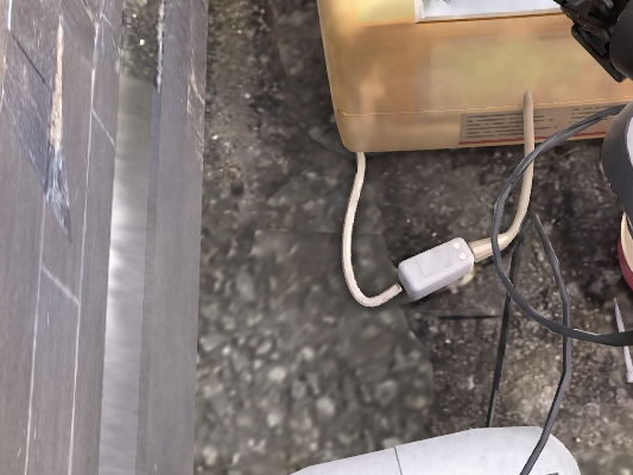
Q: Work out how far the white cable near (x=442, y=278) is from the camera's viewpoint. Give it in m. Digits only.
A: 1.35
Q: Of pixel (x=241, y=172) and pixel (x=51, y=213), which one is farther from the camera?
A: pixel (x=241, y=172)
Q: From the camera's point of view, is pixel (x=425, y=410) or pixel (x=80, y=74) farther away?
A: pixel (x=425, y=410)
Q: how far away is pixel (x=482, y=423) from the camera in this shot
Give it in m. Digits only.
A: 1.35
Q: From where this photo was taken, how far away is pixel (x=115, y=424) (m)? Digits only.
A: 1.14
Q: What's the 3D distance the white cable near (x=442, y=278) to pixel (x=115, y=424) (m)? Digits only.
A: 0.39
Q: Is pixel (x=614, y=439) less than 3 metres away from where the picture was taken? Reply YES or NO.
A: YES
